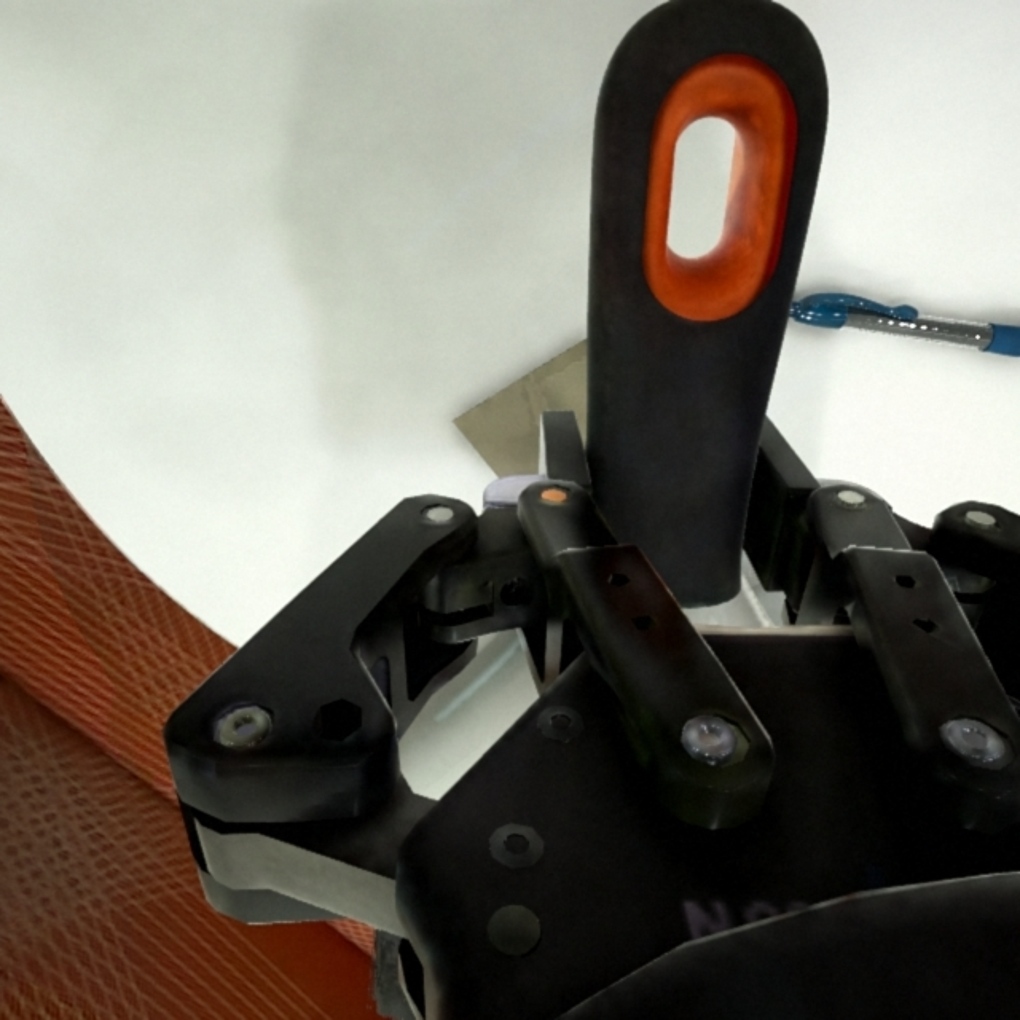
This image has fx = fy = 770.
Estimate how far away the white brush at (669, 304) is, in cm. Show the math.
True span ≈ 3.4 cm
Opposite edges: (588, 296), (788, 318)
Span in the image = √((788 − 588)² + (318 − 296)²) = 201 px
Distance from the camera = focal length × true span / span in the image = 770 × 3.4 / 201 = 13.0 cm
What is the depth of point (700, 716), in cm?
7.5
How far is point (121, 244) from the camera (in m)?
0.292
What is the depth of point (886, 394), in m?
0.327
